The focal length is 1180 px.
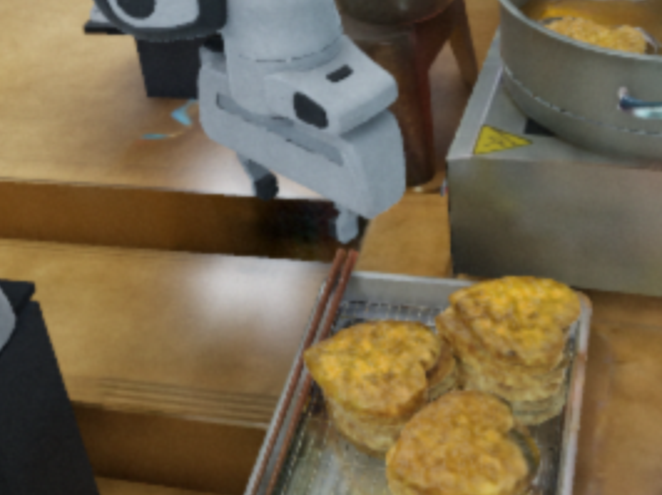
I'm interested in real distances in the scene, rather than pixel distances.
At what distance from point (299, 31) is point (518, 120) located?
516 mm

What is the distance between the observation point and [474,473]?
3.394 ft

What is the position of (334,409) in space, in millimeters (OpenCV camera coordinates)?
(3, 158, 1170)

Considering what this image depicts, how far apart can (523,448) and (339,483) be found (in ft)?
0.650

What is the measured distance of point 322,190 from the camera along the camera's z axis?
0.897 m

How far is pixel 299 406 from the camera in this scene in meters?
1.176

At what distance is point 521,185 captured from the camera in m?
1.249

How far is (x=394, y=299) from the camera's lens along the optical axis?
1.331 m

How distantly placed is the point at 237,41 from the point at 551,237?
21.74 inches

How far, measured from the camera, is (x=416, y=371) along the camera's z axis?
3.704 ft

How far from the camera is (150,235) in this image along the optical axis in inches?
64.97

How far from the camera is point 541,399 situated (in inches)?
45.51

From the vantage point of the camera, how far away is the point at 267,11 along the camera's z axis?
31.90 inches

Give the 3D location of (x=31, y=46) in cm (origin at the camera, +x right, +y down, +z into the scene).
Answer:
(-51.2, -34.4, 198.7)

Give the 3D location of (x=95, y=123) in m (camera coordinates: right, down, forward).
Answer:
(-0.353, -0.187, 1.757)

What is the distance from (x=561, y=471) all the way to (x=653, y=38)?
0.493 meters

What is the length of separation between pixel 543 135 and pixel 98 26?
0.763 meters
